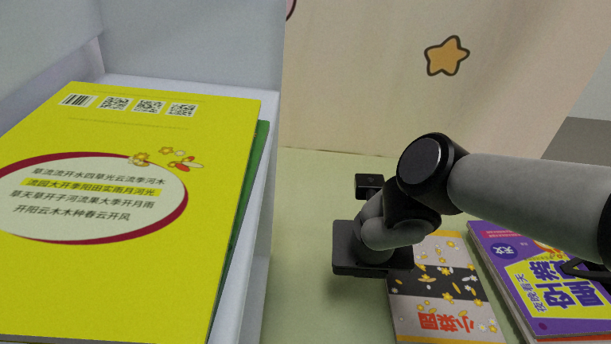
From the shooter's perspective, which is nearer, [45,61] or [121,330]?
[121,330]

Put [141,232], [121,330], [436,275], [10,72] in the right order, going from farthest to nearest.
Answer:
[436,275], [10,72], [141,232], [121,330]

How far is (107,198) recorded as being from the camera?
0.705 feet

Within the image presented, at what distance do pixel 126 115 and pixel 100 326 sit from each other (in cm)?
17.8

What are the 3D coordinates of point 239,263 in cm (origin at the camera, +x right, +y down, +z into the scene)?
(-3.9, 5.3, 22.4)

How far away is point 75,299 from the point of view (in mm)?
163

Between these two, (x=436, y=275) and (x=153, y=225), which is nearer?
(x=153, y=225)

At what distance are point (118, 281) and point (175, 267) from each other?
0.080 ft

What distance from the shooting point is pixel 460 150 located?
1.100 feet

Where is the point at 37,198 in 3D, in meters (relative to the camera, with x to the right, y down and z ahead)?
(-0.147, 0.015, 0.209)

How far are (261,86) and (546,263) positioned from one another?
1.653 feet

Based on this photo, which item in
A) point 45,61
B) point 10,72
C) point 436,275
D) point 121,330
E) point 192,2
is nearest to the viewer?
point 121,330

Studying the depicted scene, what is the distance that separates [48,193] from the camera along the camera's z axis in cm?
21.4

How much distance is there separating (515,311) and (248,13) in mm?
510

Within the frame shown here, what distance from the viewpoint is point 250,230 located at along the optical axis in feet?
0.81

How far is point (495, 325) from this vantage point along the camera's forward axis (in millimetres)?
523

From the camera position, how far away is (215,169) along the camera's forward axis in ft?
0.81

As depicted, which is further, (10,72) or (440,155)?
(440,155)

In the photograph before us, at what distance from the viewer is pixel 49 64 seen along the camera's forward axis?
30.6 centimetres

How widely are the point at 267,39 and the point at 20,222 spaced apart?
0.895 feet

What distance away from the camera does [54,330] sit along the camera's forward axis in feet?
0.50

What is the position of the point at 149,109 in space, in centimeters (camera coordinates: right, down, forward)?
(-12.2, -4.9, 30.0)

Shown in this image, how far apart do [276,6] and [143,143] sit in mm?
195
